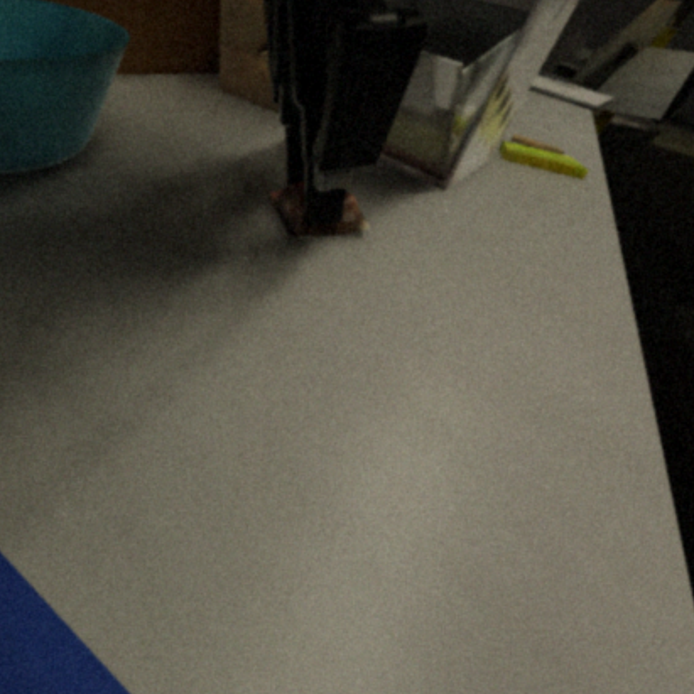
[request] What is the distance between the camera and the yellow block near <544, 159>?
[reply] 40cm.
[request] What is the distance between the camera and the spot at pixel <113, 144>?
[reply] 22cm.
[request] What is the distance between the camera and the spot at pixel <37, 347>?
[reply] 12cm.
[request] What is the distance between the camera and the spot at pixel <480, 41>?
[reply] 29cm.
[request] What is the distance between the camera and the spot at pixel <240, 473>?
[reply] 12cm.
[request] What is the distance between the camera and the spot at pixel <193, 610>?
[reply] 9cm.
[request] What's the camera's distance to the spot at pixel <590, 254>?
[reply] 29cm.
